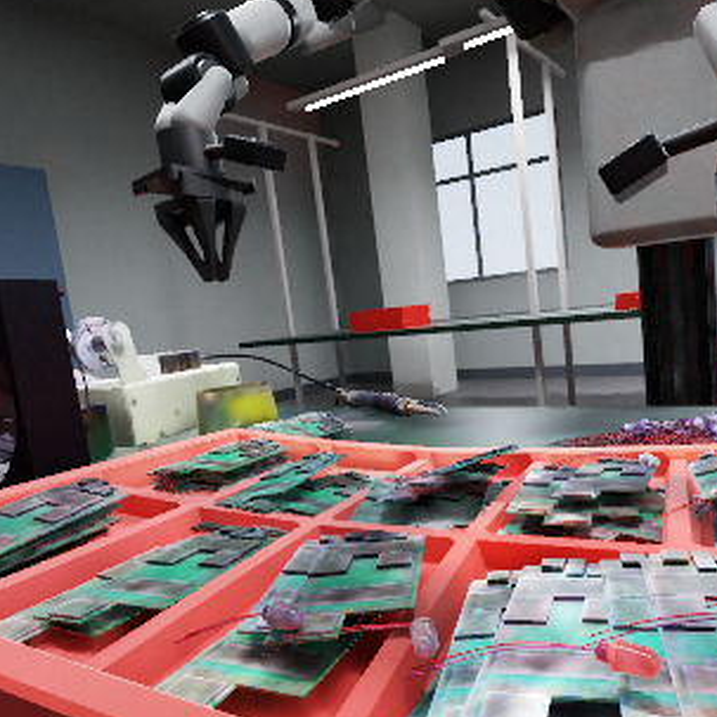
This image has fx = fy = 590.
> How much distance separates the camera from the circuit boards at column 666, row 606? In m, please.
0.14
> Is point column 474, row 701 more in the foreground than the green circuit board at column 8, row 521? True or false?
True.
> Give me the depth of point column 630, row 469. In m, please.
0.27
> camera to point column 609, row 606 distance pls
In m, please.
0.15
